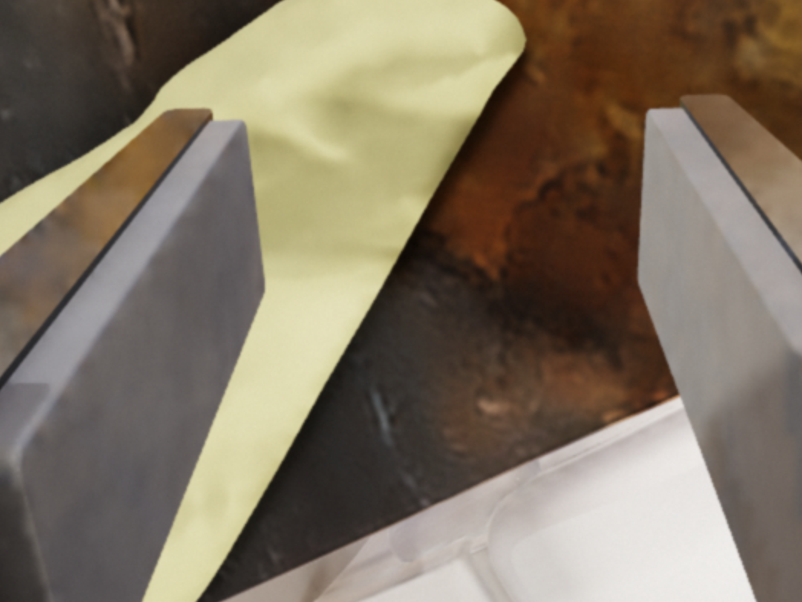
**Question:** Measured only along the gripper's pointing direction, how far away from the fingertips is pixel <394, 32>?
[a] 5 cm
[b] 9 cm
[c] 6 cm
**Answer:** b

**Question:** Do I correct left or right to get aligned with pixel <394, 32>?
[a] right
[b] left
**Answer:** b

**Question:** Is my end effector aligned on pixel <443, 81> inside 3 cm?
[a] No
[b] Yes
**Answer:** b

**Question:** What advance is still needed to bring the fingertips level with pixel <443, 81>?
[a] 9 cm
[b] 6 cm
**Answer:** a

